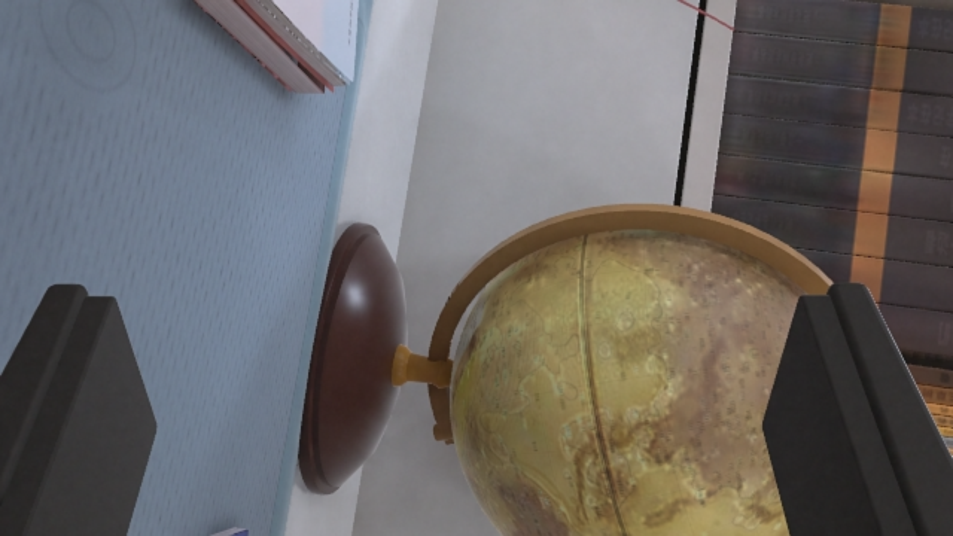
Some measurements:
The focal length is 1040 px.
Moving straight along its axis, the tool tip reaches the level of point [764, 517] after 192 millimeters.
Projected onto the approach axis, the distance from the fingertips to the thin book near [325, 18] comes to 258 millimeters.
The left/right gap between the gripper fingers and the book near [234, 21] measures 76 millimeters to the left.
The gap between the jaw tips and point [773, 271] is about 410 millimeters.
The axial distance from the jaws to the book near [234, 21] is 219 millimeters.
